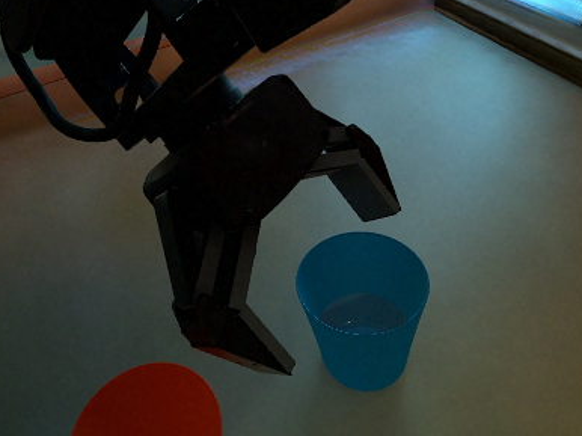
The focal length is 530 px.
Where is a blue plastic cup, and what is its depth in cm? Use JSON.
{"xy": [335, 288], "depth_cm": 37.1}
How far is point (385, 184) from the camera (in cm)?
30.1
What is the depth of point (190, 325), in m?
0.233
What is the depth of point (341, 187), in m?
0.314
